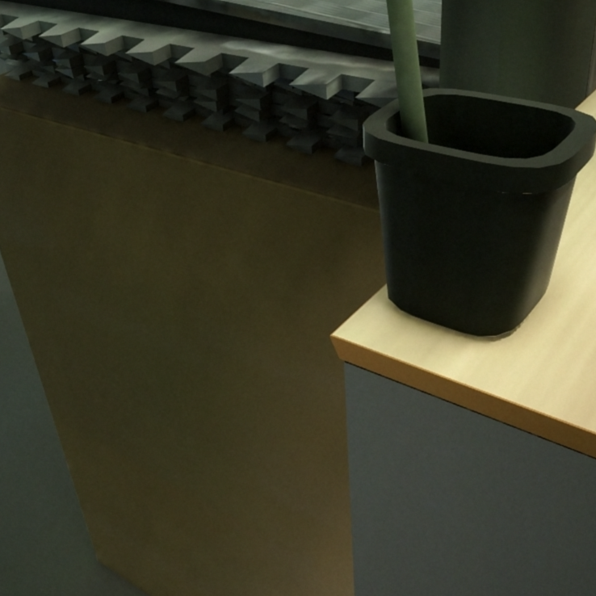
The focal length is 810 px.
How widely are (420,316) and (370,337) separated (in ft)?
0.055

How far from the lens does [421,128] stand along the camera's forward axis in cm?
23.1

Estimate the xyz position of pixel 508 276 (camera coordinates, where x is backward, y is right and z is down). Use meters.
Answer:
(-0.218, 0.057, -0.006)

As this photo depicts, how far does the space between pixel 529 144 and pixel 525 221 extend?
0.038 metres

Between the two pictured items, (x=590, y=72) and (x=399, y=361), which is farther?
(x=590, y=72)

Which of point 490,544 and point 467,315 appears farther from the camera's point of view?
point 490,544

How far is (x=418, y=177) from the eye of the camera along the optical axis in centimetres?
21.5

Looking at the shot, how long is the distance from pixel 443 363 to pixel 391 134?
6.5 cm

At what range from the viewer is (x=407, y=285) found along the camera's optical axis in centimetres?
23.7

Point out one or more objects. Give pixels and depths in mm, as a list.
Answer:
- green rod (406, 35): 218 mm
- black container (476, 241): 215 mm

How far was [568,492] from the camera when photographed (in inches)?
8.64

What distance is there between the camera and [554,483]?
22.1cm

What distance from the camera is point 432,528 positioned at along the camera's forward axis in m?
0.263

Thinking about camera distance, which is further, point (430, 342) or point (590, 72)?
point (590, 72)

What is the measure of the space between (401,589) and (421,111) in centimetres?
17.0

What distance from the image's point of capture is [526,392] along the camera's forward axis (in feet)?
0.698

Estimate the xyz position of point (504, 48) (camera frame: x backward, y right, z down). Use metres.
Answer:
(-0.448, 0.115, -0.138)

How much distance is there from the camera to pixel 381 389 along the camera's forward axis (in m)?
0.244
